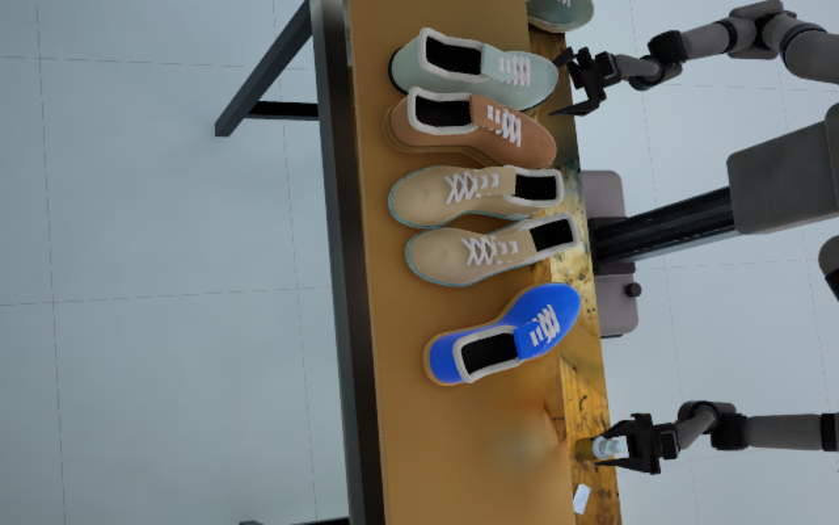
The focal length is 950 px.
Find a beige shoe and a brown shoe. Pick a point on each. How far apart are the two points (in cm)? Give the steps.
Beige shoe: at (451, 200), depth ~ 135.5 cm
Brown shoe: at (454, 133), depth ~ 133.6 cm
Offset across the image ~ 9.3 cm
Depth offset = 135.5 - 133.6 = 1.9 cm
Straight-line distance = sqrt(offset across the image**2 + depth offset**2) = sqrt(9.3**2 + 1.9**2) = 9.5 cm
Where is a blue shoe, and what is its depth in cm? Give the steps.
Location: (506, 348)
Edges: (429, 377), (579, 297)
Span in pixels = sqrt((579 - 429)**2 + (377 - 297)**2) = 170 px
Physical span ~ 26.0 cm
Distance = focal length * physical span / span in pixels = 950 * 26.0 / 170 = 145.3 cm
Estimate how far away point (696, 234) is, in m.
2.186
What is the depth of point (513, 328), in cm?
132.5
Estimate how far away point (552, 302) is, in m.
1.403
